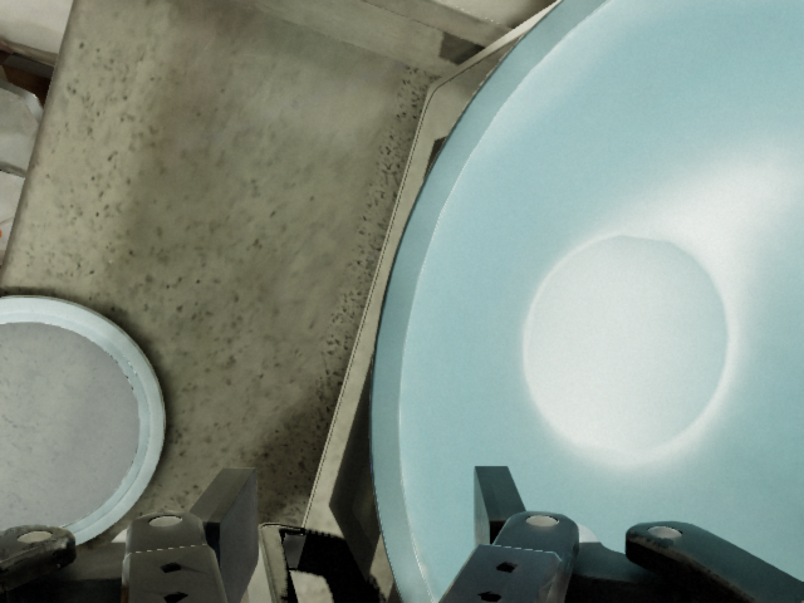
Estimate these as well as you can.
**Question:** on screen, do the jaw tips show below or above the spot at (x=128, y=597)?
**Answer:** Above.

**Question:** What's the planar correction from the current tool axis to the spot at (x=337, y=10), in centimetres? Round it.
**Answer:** 4 left / 22 up

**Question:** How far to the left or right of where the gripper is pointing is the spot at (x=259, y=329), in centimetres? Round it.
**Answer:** 10 left

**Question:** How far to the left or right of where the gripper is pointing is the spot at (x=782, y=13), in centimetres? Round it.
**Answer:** 14 right

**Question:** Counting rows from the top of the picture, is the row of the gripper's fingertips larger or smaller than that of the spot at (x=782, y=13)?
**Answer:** Larger.

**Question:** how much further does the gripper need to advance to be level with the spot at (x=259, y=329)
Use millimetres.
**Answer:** 425

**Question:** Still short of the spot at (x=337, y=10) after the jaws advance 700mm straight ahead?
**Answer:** Nope.

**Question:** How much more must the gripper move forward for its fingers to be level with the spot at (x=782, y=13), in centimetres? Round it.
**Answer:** 11

